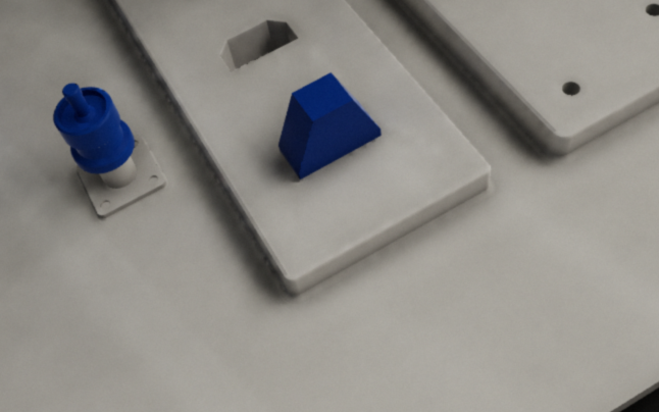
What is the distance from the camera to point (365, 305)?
0.551 ft

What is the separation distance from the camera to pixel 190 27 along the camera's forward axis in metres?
0.203

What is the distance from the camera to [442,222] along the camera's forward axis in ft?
0.578

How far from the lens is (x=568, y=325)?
16.2 centimetres

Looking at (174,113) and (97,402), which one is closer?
(97,402)

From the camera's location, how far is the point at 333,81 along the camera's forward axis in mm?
167

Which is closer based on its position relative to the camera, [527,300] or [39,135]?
[527,300]

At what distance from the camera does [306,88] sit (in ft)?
0.547

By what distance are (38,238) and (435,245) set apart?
0.091 m

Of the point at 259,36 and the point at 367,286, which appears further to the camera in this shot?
the point at 259,36

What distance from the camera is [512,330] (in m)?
0.162

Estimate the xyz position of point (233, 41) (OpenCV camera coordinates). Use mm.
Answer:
(-24, -41, 201)

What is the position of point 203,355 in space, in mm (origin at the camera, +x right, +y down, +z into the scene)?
(-26, 31, 166)

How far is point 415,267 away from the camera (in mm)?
171

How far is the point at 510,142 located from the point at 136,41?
10.1 centimetres

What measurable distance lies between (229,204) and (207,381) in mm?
42

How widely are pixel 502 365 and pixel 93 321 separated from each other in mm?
85
